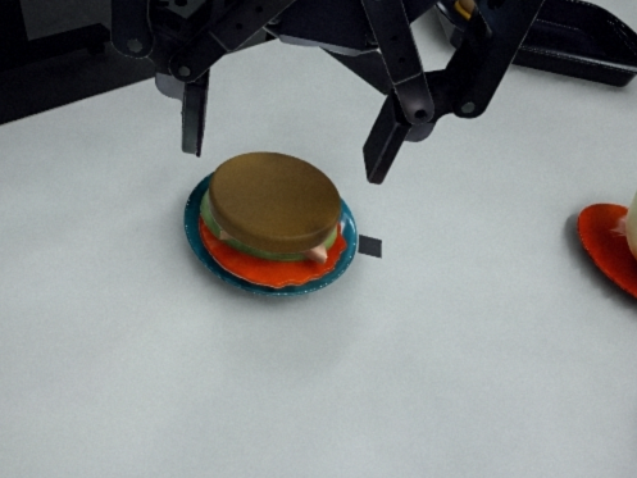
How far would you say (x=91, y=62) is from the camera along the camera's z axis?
5.106 feet

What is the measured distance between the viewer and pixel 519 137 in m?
0.422

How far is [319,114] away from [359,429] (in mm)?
234

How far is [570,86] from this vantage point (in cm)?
51.0

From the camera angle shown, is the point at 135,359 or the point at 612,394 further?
the point at 612,394

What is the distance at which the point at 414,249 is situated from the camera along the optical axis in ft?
1.010

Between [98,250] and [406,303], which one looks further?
[406,303]

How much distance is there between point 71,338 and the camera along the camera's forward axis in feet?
0.713

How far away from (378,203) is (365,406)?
140 millimetres

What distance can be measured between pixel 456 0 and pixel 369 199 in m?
0.373

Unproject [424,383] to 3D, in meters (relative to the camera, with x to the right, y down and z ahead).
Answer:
(0.054, 0.073, 0.250)

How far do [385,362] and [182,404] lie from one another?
4.02 inches

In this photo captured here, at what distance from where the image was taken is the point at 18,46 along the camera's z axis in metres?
1.340

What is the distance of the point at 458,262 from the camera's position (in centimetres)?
31.0

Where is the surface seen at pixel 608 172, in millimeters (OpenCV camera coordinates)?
(243, -56, 422)

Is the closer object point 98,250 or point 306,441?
point 306,441

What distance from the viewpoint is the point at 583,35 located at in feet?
1.985
